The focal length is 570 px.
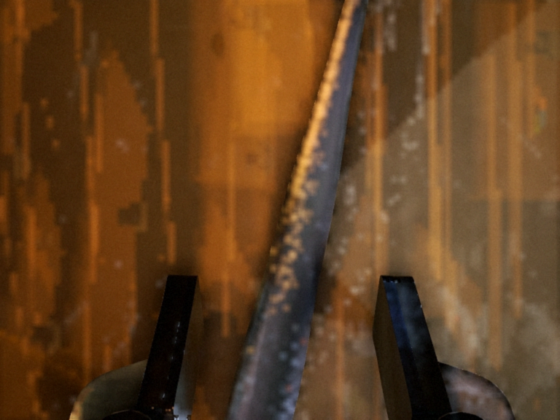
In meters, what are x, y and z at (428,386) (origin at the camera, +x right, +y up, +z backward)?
(0.027, -0.032, -0.105)

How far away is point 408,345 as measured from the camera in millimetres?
113

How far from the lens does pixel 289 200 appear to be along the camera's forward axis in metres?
0.133

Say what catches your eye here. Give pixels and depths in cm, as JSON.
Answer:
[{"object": "metal spoon", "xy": [278, 378], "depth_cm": 13.8}]

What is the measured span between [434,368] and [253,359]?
0.155 feet

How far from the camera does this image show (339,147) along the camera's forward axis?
13.2 cm

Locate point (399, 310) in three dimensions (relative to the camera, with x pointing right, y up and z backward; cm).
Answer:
(2.5, -2.1, -12.1)

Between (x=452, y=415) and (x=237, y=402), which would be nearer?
(x=452, y=415)

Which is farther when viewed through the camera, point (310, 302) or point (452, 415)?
point (310, 302)

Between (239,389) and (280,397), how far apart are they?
0.033ft

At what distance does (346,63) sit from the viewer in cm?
13.0

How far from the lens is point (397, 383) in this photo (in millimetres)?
113

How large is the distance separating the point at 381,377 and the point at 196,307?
0.148 ft

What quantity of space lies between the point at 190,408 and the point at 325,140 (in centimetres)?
6.6

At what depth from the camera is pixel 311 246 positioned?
0.439 ft

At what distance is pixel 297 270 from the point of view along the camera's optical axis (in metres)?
0.135

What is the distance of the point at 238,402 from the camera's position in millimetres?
139
